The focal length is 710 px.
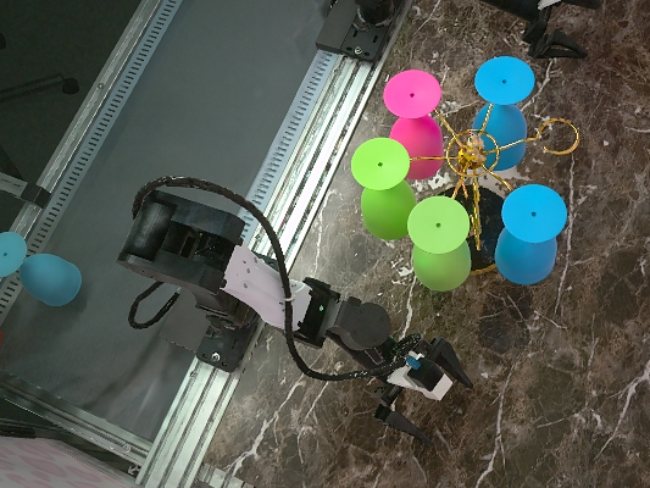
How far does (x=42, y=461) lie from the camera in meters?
1.031

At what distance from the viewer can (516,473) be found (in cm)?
103.0

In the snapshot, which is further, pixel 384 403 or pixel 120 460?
pixel 120 460

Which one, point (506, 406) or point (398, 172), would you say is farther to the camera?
point (506, 406)

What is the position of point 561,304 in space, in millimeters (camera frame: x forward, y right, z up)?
(1101, 371, -95)

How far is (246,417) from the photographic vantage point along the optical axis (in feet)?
3.710

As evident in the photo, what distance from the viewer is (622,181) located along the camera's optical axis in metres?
1.151

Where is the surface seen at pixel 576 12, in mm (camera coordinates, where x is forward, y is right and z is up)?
(1271, 456, 419)

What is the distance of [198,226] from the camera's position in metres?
0.789

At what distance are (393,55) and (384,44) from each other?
0.112ft

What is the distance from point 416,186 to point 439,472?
47.0cm

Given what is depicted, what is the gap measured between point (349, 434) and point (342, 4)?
0.795 meters

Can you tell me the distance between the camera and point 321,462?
1086 mm

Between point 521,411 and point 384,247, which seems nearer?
point 521,411

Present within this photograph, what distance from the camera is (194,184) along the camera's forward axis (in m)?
0.774

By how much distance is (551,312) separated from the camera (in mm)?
1099

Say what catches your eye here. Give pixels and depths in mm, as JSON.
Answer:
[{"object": "green wine glass", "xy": [388, 173], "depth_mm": 894}, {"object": "gold wine glass rack", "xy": [487, 225], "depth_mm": 1145}, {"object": "pale blue wine glass", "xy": [49, 278], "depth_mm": 1187}]

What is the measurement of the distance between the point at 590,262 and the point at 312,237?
0.457 m
